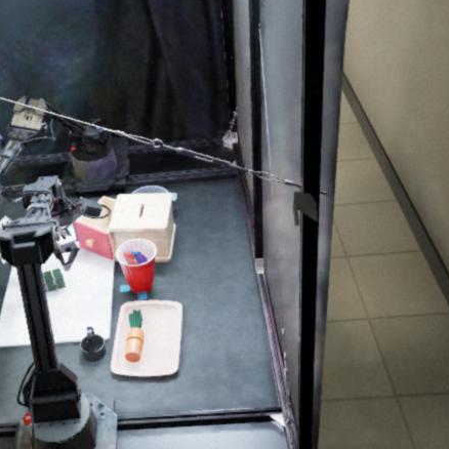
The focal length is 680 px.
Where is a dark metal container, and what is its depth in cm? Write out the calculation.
Pixel: (85, 342)
Endpoints: (92, 327), (92, 361)
Apparent span = 361 - 327 = 34 px
True span ~ 7.6 cm
Distance = focal length * true span / apparent span = 680 * 7.6 / 34 = 152.0 cm
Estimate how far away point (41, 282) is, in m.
1.188
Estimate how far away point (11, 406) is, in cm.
144.1
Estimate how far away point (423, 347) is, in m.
2.361
